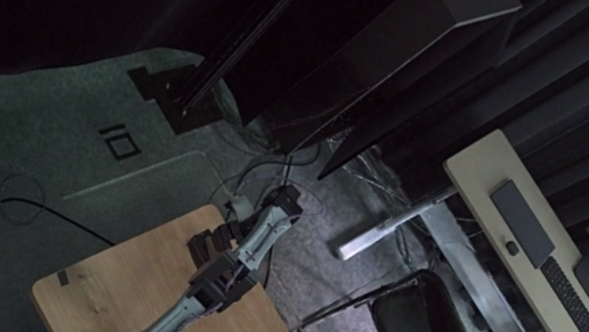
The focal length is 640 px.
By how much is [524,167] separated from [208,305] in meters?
2.022

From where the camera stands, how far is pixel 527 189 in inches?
111.07

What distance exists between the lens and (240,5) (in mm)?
2479

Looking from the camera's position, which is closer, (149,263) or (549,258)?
(149,263)

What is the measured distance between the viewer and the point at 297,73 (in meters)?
2.423

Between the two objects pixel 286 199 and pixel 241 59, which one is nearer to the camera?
pixel 286 199

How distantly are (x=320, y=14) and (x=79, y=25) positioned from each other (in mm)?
853

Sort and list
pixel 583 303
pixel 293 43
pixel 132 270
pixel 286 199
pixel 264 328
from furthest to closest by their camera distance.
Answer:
pixel 583 303
pixel 293 43
pixel 264 328
pixel 132 270
pixel 286 199

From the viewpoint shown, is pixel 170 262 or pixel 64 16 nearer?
pixel 170 262

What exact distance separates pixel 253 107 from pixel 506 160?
1.128m

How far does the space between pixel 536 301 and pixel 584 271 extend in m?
0.459

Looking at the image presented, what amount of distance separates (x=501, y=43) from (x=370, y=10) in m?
0.579

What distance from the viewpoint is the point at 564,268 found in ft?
8.879

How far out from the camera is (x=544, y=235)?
2686 millimetres

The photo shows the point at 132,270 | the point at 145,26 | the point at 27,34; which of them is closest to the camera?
the point at 132,270

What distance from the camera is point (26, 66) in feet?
6.918

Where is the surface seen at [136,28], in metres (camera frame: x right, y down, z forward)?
(-0.563, -0.491, 2.274)

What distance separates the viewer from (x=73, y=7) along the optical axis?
1.947 meters

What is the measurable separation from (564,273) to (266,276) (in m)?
1.240

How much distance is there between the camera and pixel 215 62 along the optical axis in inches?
100.72

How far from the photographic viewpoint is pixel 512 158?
9.402ft

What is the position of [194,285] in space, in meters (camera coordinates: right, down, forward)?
(-0.204, 0.244, 1.287)

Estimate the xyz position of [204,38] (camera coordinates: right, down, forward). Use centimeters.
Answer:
(-36.7, -52.1, 261.6)
